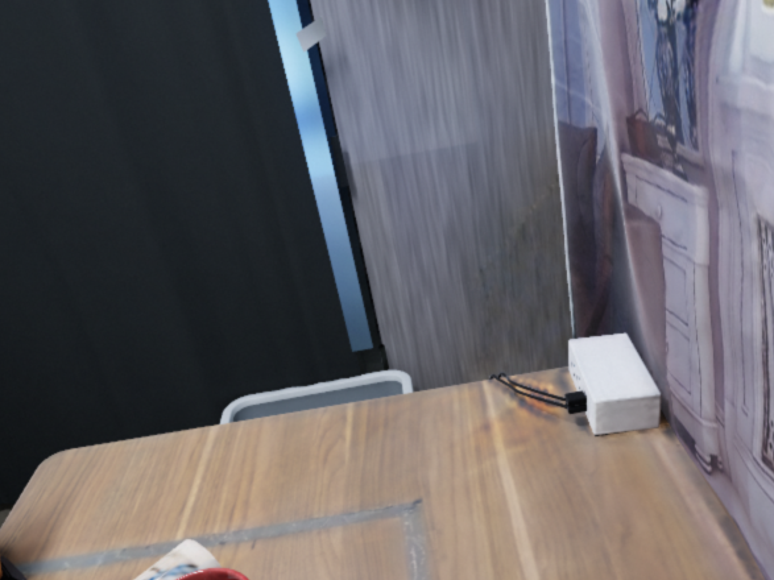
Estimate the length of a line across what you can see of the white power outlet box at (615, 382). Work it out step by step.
True size ≈ 8.8 cm
Opposite edges: (576, 388), (652, 378)
Size in the image = √((652 − 576)² + (388 − 378)²) = 77 px
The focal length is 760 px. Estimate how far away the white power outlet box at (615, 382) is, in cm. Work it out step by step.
Depth = focal length × true size ÷ size in the image = 760 × 8.8 ÷ 77 = 86.9 cm
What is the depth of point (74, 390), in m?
2.169
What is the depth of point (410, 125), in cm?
190.1
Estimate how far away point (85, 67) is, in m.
1.731
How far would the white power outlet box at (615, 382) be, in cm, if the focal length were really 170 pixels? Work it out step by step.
Depth = focal length × true size ÷ size in the image = 170 × 8.8 ÷ 77 = 19.4 cm
